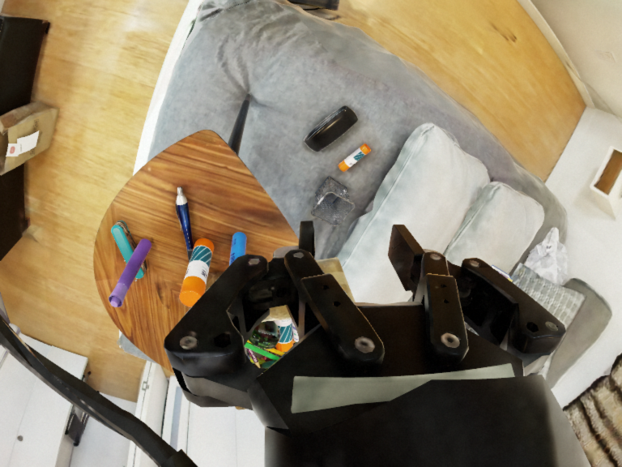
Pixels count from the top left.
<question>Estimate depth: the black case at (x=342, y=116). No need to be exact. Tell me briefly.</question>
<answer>Somewhere near 0.72 m.</answer>
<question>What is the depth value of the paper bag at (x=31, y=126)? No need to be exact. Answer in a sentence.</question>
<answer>I'd say 0.80 m.</answer>
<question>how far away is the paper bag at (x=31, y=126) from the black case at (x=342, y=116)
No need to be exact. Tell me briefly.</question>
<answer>Best guess: 1.30 m.</answer>
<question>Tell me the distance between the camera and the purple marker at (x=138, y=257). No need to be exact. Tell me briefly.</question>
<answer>Roughly 0.33 m from the viewpoint.</answer>
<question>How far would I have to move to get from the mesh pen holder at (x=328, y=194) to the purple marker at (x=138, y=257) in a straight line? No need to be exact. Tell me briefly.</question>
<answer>Roughly 0.67 m in a straight line.</answer>
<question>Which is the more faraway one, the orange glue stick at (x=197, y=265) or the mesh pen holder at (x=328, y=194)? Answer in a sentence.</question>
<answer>The mesh pen holder is more distant.</answer>
